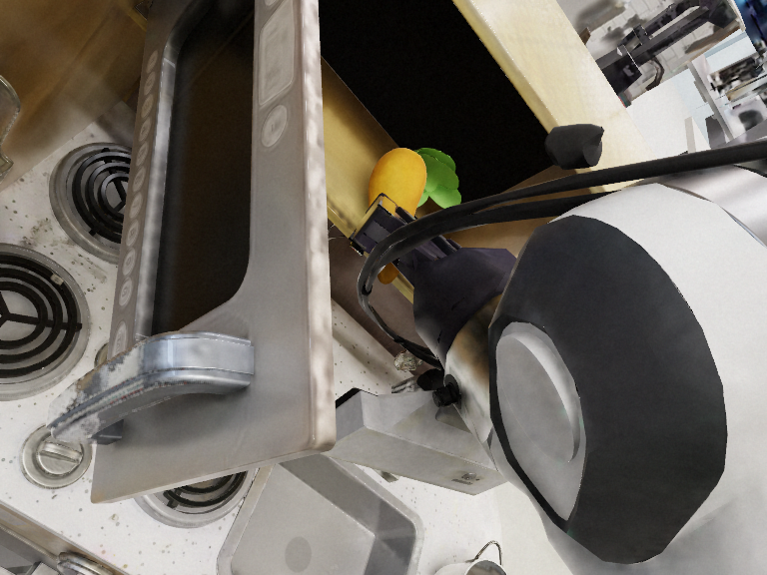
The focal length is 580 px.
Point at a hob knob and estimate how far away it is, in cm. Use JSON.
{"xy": [65, 461], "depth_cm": 46.8}
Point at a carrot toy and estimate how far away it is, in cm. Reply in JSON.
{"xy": [395, 176], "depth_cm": 43.2}
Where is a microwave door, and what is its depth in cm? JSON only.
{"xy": [261, 263], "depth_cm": 19.8}
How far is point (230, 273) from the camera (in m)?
0.230
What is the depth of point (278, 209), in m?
0.198
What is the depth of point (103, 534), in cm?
48.0
